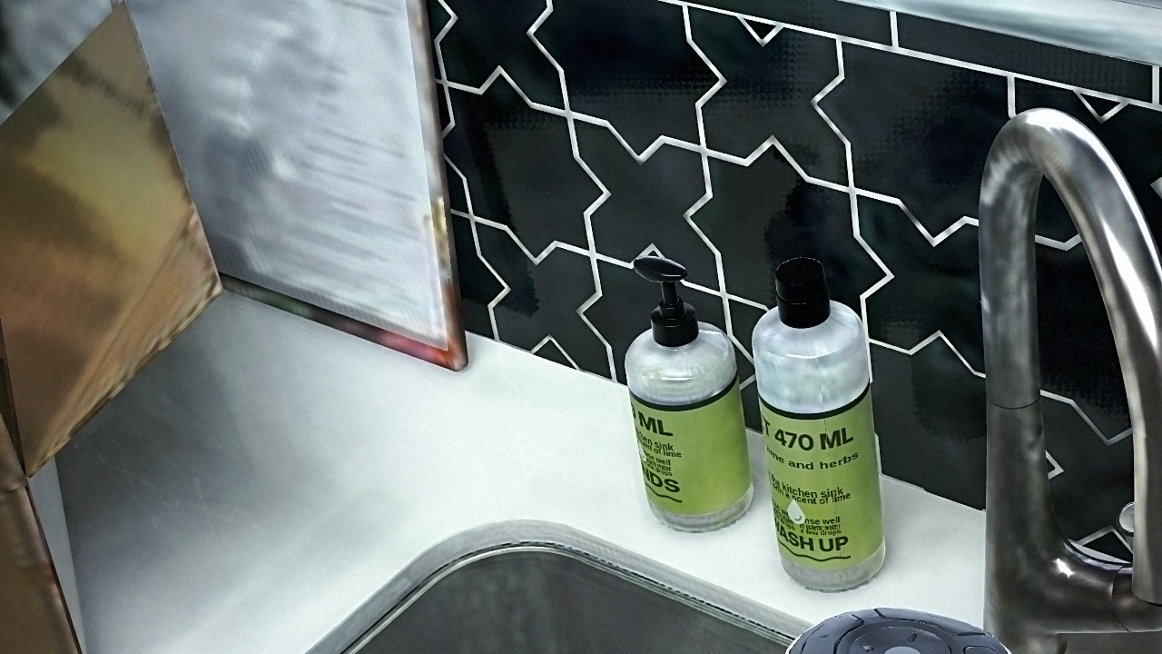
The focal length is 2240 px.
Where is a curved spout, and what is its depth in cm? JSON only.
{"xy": [1116, 226], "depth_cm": 93.6}
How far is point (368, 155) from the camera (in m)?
1.532
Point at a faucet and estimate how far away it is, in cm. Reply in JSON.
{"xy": [1071, 585], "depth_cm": 120.0}
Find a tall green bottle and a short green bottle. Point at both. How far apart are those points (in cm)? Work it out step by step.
Tall green bottle: at (843, 540), depth ≈ 130.4 cm
Short green bottle: at (713, 446), depth ≈ 135.4 cm
Difference across the image ≈ 9.0 cm
Depth difference = 135.4 − 130.4 = 5.0 cm
Straight-line distance = √(difference across the image² + depth difference²) = √(9.0² + 5.0²) = 10.3 cm
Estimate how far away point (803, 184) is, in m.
1.317
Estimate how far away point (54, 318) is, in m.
1.341
